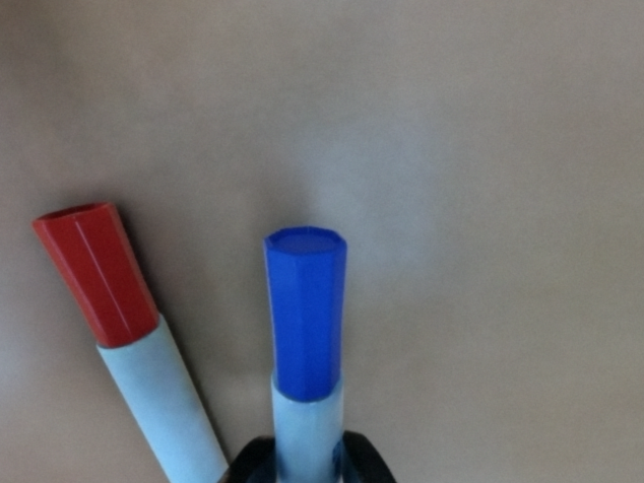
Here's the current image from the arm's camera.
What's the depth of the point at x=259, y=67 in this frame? 69 millimeters
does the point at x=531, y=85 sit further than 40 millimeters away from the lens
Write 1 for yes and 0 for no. 1
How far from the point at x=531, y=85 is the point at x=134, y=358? 119 millimeters
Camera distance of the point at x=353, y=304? 93 millimeters
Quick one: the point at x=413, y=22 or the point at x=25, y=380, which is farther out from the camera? The point at x=25, y=380
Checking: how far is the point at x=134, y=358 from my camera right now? 77 millimeters
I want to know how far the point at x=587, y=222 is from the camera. 87 millimeters
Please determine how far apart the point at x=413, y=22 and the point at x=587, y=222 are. 72 millimeters
